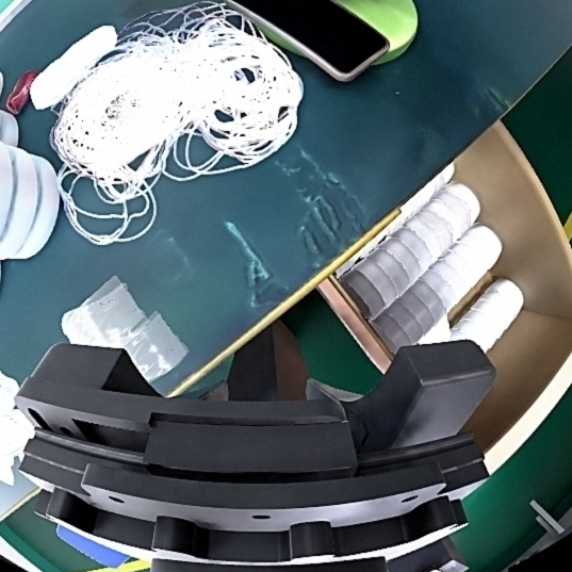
Compare the depth of the plastic-wrapped cylinder near (443, 227) and the black phone near (303, 26). Which is farther? Answer in a sentence.
Answer: Of the two, the plastic-wrapped cylinder near (443, 227) and the black phone near (303, 26), the farther is the plastic-wrapped cylinder.
Compare the depth of the spot at pixel (23, 373) and the spot at pixel (263, 48). Which is farther? Answer in a sentence.
Answer: Of the two, the spot at pixel (23, 373) and the spot at pixel (263, 48), the farther is the spot at pixel (23, 373).
Compare the depth of the spot at pixel (209, 267) and the spot at pixel (207, 443). Which is farther? Answer in a sentence.
Answer: Of the two, the spot at pixel (209, 267) and the spot at pixel (207, 443), the farther is the spot at pixel (209, 267).
Compare the depth of the spot at pixel (506, 140) and the spot at pixel (218, 455). Which is farther? Answer in a sentence.
Answer: Of the two, the spot at pixel (506, 140) and the spot at pixel (218, 455), the farther is the spot at pixel (506, 140).
